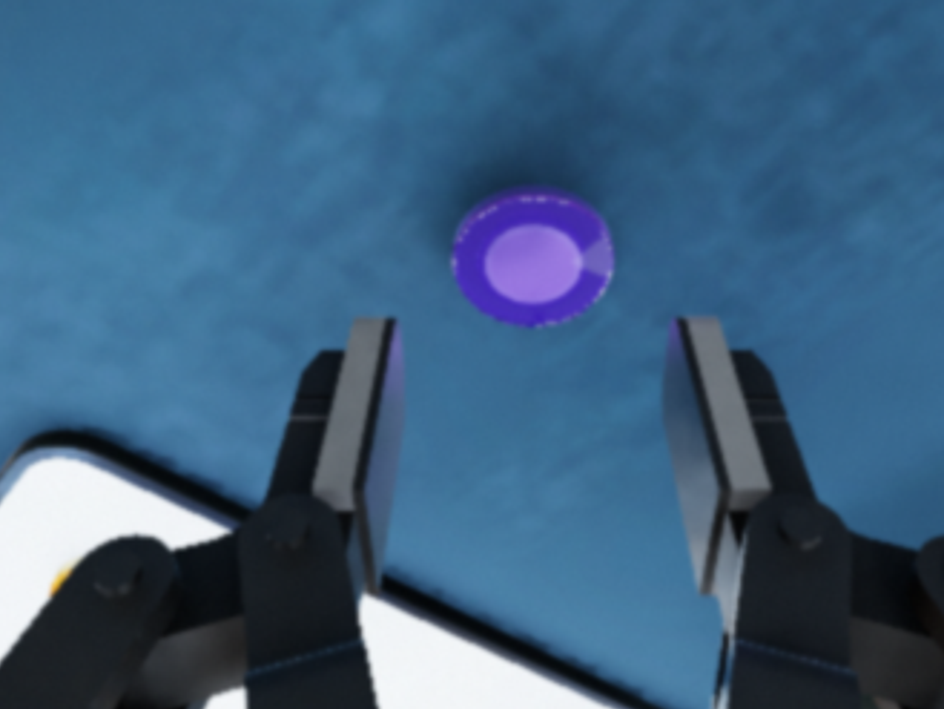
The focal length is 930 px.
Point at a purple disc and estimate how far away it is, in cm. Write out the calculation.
Location: (523, 254)
Opposite edges: (453, 256), (613, 256)
Size in pixels = 613 - 453 = 160 px
True size ≈ 2.9 cm
Distance = focal length · true size / size in pixels = 930 · 2.9 / 160 = 16.9 cm
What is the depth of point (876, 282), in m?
0.18
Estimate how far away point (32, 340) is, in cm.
19.2
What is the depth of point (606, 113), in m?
0.16
